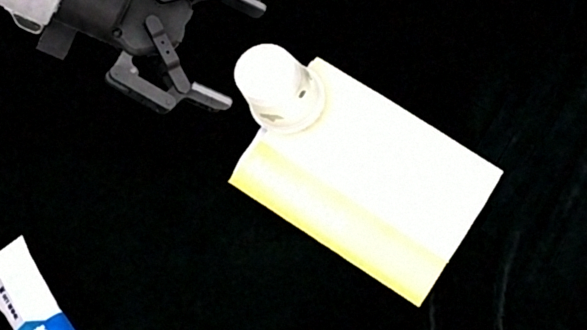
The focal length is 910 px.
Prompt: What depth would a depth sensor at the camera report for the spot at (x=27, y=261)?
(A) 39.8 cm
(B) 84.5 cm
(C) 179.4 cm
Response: B

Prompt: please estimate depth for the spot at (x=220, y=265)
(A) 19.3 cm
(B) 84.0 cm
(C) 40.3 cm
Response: B

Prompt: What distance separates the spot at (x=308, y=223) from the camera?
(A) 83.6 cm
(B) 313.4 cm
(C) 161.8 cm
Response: A

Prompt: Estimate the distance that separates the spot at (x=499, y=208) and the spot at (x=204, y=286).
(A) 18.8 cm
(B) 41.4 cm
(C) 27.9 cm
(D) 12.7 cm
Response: C

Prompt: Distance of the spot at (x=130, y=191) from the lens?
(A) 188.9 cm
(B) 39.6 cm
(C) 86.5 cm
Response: C

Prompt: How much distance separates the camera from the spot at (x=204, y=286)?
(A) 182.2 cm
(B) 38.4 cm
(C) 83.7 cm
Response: C

